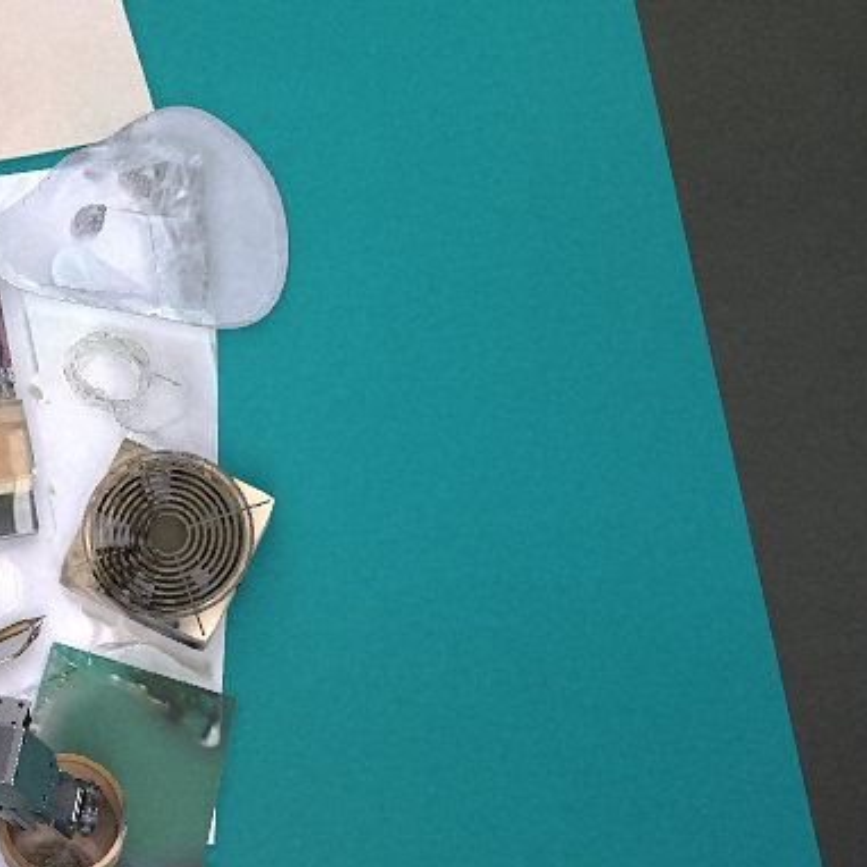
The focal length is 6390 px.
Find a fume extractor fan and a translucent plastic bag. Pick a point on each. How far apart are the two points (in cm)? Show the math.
Fume extractor fan: at (171, 525), depth ≈ 446.8 cm
Translucent plastic bag: at (196, 207), depth ≈ 453.5 cm
Difference in the image plane ≈ 22.6 cm
Depth difference = 453.5 - 446.8 = 6.7 cm
Total distance = √(difference in the image plane² + depth difference²) = √(22.6² + 6.7²) = 23.6 cm
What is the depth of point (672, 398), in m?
4.539
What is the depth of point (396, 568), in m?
4.501
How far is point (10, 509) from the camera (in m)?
4.485
